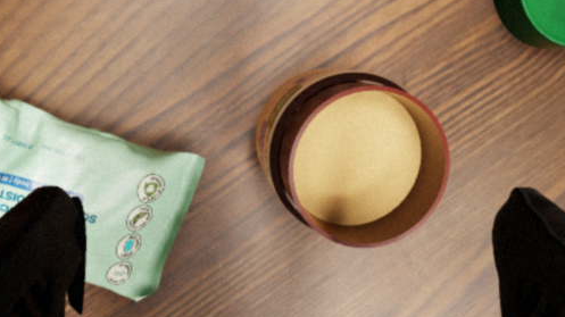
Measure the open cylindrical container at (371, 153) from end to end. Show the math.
True span ≈ 8.5 cm
Edge pixels: (268, 99), (434, 210)
Span in the image = √((434 − 268)² + (210 − 99)²) = 200 px
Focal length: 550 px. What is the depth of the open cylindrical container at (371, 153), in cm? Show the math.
Distance = focal length × true span ÷ span in the image = 550 × 8.5 ÷ 200 = 23.4 cm
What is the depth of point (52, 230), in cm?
9.4
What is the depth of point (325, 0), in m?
0.265
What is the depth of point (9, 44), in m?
0.251
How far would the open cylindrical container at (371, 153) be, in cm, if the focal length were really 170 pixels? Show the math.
Distance = focal length × true span ÷ span in the image = 170 × 8.5 ÷ 200 = 7.2 cm
